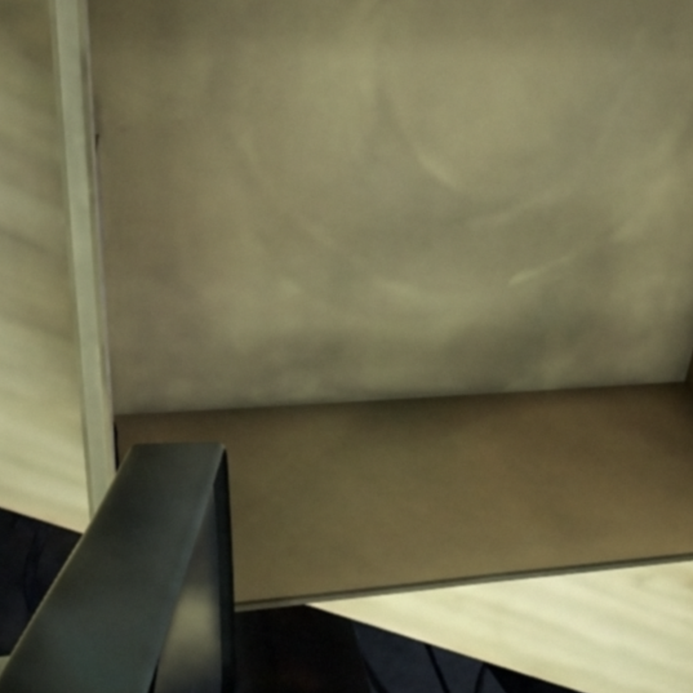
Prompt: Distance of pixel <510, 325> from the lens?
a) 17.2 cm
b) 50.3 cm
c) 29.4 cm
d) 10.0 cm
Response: c

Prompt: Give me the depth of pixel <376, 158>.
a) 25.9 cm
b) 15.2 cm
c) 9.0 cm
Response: a

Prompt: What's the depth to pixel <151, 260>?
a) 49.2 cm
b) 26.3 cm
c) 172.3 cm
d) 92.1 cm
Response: b

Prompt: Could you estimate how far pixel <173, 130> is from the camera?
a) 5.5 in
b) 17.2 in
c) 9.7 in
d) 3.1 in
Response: c

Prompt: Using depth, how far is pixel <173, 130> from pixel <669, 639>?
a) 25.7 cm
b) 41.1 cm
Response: a

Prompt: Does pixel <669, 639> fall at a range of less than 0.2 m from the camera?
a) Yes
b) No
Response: b

